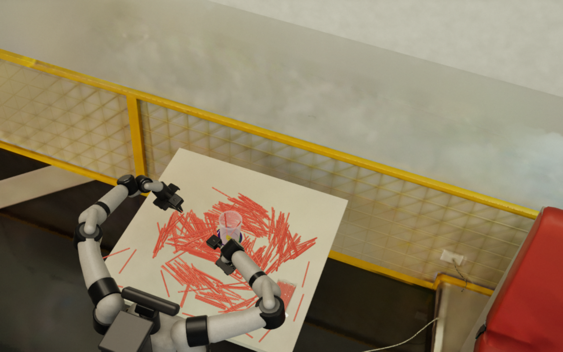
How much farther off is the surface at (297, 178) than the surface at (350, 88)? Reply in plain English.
Relative to the camera, the surface at (297, 178) is deeper than the surface at (350, 88) by 1.6ft.
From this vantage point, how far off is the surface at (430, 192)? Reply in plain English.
The distance between the lens and the surface at (430, 192) is 10.0ft.
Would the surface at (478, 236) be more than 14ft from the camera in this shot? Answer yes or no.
No.
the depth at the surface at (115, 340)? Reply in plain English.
The surface at (115, 340) has a depth from the camera of 6.0ft.
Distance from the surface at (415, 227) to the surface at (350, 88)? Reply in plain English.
Taking depth into account, the surface at (350, 88) and the surface at (415, 227) are 2.8ft apart.
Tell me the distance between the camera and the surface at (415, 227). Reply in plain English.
The surface at (415, 227) lies at roughly 10.7ft from the camera.
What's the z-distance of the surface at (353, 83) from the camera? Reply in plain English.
As far as I can tell, the surface at (353, 83) is 9.1ft from the camera.
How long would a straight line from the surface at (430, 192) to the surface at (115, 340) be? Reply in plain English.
The distance separating the surface at (430, 192) and the surface at (115, 340) is roughly 5.6ft.
